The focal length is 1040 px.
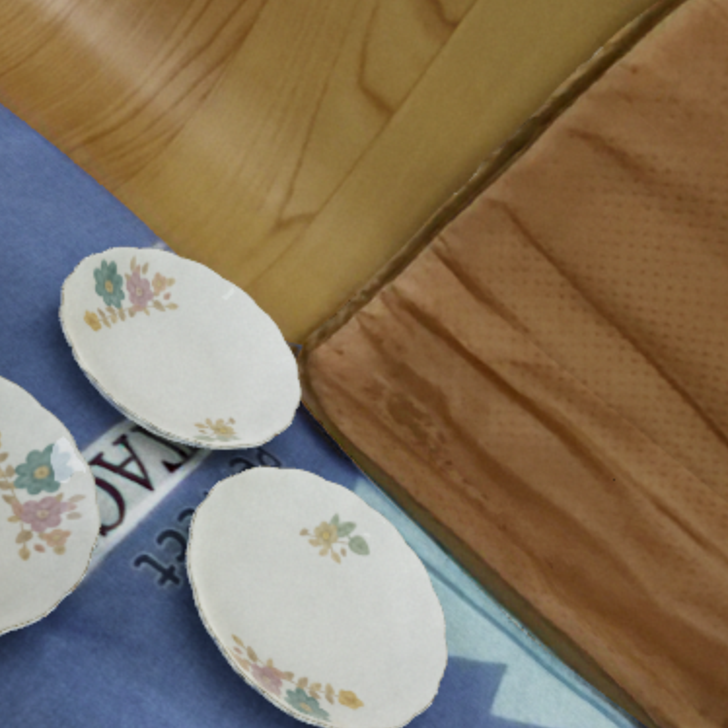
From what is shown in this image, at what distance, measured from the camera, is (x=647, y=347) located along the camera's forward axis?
20.09 inches

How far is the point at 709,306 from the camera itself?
0.49 metres

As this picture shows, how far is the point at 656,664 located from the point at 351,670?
0.589ft

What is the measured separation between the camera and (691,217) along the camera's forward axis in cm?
47.8

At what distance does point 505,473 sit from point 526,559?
0.05 m

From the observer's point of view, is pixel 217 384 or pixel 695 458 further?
pixel 695 458

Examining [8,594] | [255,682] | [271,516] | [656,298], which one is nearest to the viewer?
[8,594]

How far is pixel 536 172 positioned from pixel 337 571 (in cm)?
21.1

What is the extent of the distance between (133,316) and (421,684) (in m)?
0.20

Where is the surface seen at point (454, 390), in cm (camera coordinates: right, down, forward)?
(4.6, 1.4, 53.9)

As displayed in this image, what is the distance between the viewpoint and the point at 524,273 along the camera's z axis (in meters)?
0.52

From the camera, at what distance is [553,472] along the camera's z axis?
538 millimetres

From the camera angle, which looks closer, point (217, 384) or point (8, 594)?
point (8, 594)

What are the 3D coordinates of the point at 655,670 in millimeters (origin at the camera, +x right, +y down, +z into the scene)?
(136, 144, 497)

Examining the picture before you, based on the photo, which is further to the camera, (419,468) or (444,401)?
(444,401)

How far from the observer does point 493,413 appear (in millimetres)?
539

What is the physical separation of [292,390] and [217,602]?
119 millimetres

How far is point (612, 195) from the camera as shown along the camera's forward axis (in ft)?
1.59

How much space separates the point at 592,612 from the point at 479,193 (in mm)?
208

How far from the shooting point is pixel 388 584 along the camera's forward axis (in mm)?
429

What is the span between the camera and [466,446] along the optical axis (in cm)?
52.7

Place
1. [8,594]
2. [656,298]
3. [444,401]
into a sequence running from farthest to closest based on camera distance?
1. [444,401]
2. [656,298]
3. [8,594]

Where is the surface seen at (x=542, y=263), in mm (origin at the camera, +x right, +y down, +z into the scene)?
(85, -48, 511)
